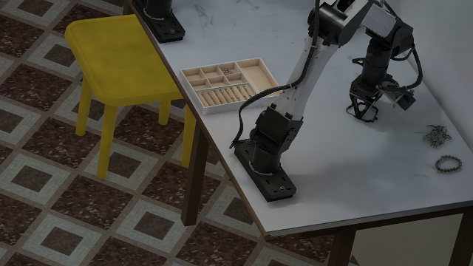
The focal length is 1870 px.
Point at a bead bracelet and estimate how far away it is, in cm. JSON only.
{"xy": [459, 161], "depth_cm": 439.3}
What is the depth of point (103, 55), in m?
5.220
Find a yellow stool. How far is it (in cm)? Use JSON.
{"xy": [116, 57], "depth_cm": 522.0}
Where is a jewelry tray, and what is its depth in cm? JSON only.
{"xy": [205, 101], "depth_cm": 441.9}
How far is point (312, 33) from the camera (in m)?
4.129
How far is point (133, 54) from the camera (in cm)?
524.2
